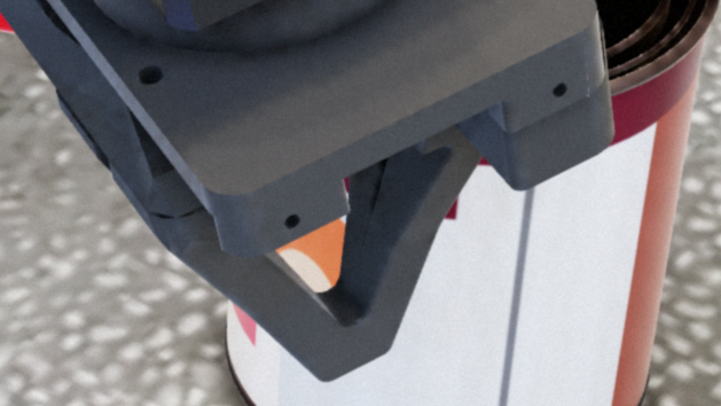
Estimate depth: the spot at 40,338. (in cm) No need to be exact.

Approximately 75 cm.

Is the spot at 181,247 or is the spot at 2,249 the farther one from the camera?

The spot at 2,249.

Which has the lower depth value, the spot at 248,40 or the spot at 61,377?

The spot at 248,40.

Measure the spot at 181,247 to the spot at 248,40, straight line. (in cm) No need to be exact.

Approximately 4 cm.

